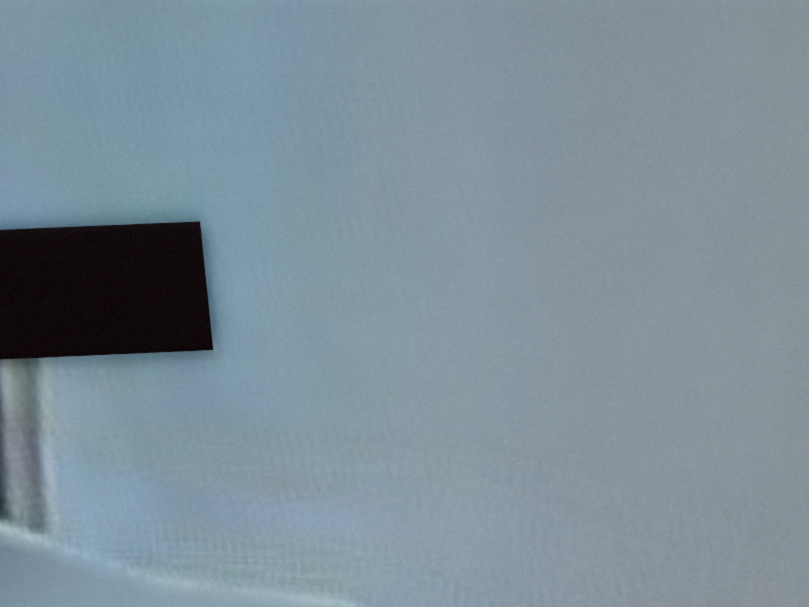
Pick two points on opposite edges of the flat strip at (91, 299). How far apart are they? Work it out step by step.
Actual size ≈ 2.4 cm
Opposite edges: (88, 226), (94, 355)
Size in pixels = √((94 - 88)² + (355 - 226)²) = 129 px
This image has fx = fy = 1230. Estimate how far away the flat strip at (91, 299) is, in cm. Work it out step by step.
Distance from the camera = focal length · actual size / size in pixels = 1230 · 2.4 / 129 = 22.9 cm
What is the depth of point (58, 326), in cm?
22.4
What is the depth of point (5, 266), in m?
0.220
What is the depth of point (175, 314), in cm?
22.4
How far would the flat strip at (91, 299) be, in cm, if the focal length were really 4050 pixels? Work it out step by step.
Distance from the camera = focal length · actual size / size in pixels = 4050 · 2.4 / 129 = 75.3 cm
